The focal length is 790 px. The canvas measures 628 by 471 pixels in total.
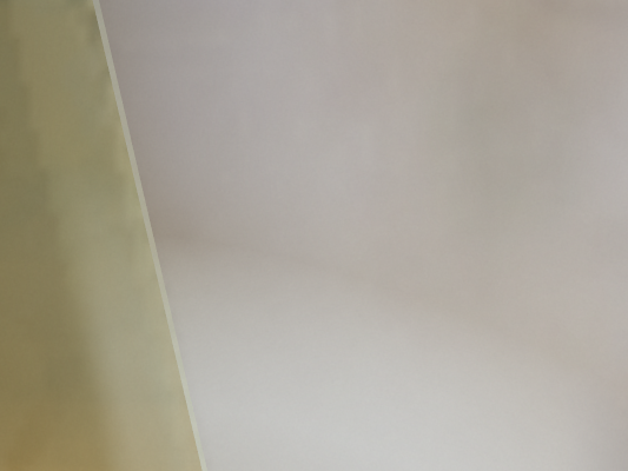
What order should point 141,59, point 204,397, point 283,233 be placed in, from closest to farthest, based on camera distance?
point 141,59
point 283,233
point 204,397

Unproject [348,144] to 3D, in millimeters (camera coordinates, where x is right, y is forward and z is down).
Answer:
(45, 1039, -119)

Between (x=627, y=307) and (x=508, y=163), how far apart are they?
0.908 ft

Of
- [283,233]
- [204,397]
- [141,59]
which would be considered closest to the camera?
[141,59]

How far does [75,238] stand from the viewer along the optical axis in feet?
2.816

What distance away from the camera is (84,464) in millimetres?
951

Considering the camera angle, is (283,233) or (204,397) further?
(204,397)

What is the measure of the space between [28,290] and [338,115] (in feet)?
1.433

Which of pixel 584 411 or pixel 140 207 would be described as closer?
pixel 140 207

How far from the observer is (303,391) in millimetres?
1155

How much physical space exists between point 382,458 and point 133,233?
0.562 m

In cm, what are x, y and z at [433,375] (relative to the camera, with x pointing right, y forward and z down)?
(17.1, 115.0, 20.1)

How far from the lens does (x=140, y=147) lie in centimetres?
103.5

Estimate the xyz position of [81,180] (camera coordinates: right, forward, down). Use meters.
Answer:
(-0.246, 0.838, -0.058)

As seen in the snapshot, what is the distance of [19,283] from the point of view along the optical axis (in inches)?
34.41

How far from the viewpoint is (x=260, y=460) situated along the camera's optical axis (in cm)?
119.2

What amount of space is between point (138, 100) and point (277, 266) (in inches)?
11.37

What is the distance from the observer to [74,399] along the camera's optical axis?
922 mm

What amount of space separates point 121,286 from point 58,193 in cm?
12.3

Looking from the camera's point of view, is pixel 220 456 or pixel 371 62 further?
pixel 220 456

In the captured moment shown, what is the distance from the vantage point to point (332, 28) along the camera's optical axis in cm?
99.1

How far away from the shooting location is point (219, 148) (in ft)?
3.404

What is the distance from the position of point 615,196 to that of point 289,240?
17.28 inches
